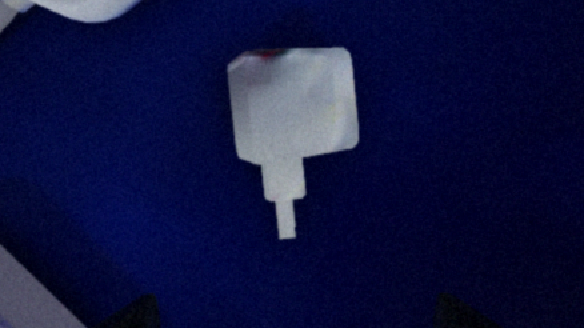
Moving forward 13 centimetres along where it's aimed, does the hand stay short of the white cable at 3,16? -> No.
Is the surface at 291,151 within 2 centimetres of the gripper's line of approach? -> No.
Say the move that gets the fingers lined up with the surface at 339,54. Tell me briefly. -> Shift 1.7 centimetres right and 7.1 centimetres up.
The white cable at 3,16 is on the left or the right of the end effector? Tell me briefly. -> Left.
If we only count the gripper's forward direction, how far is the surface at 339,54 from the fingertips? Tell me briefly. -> Roughly 4.8 centimetres ahead of the tips.
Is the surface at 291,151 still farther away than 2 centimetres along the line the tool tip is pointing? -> Yes.
